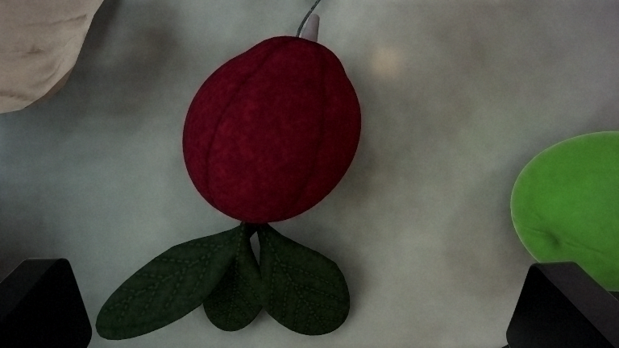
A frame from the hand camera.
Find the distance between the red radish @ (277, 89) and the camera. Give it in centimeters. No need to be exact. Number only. 12
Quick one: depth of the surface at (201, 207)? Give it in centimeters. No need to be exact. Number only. 20
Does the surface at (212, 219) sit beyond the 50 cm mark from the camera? no
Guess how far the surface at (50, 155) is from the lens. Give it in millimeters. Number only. 191
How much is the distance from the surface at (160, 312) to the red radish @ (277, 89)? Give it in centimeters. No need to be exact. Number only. 12
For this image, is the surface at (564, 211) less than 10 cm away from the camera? no
